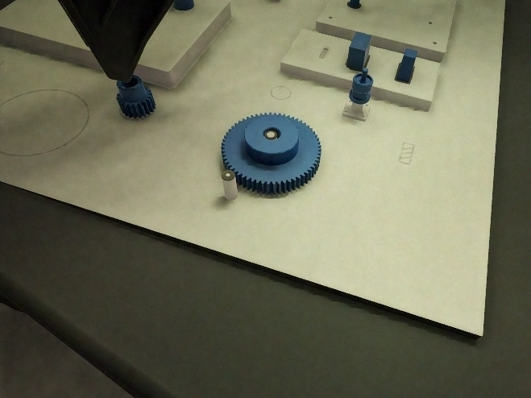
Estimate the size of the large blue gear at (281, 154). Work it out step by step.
Physical span ≈ 6.2 cm
Opposite edges: (220, 146), (319, 160)
Span in the image = √((319 − 220)² + (160 − 146)²) = 100 px
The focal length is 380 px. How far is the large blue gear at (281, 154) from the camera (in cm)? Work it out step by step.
Depth = focal length × physical span / span in the image = 380 × 6.2 / 100 = 23.6 cm
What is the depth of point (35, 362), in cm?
86.8
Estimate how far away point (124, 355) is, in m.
0.179
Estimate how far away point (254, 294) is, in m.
0.201
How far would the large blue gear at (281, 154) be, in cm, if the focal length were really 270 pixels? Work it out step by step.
Depth = focal length × physical span / span in the image = 270 × 6.2 / 100 = 16.7 cm
